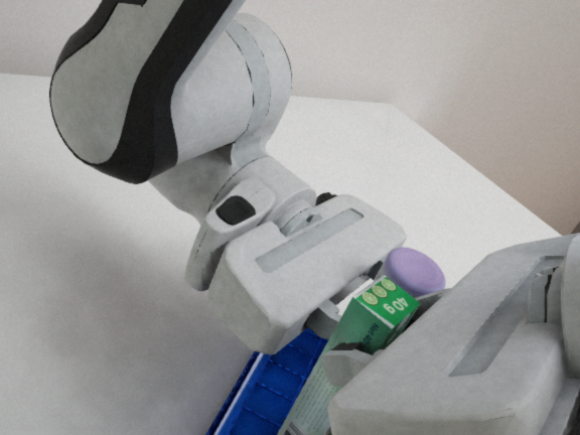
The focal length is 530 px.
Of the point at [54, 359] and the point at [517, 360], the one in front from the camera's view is the point at [517, 360].
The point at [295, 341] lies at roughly 438 mm from the camera.
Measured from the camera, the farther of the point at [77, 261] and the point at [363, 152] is the point at [363, 152].
